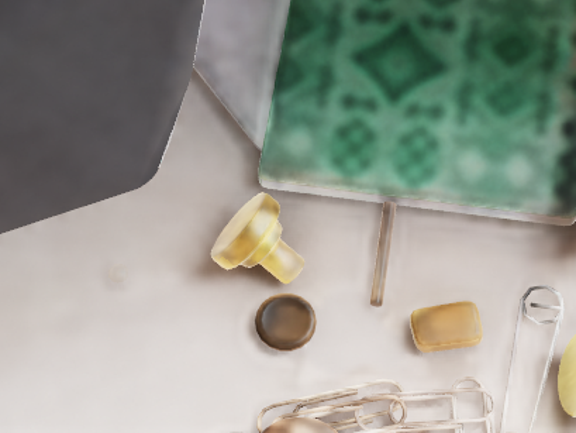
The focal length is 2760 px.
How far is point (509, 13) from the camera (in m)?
0.59
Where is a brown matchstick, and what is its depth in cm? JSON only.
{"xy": [385, 223], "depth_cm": 57.6}
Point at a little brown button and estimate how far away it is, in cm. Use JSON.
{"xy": [276, 323], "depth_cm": 56.8}
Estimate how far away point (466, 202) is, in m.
0.57
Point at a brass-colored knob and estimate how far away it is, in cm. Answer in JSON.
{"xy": [254, 232], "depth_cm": 56.1}
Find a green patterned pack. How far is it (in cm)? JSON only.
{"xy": [406, 44], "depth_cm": 58.7}
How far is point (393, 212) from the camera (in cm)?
57.7
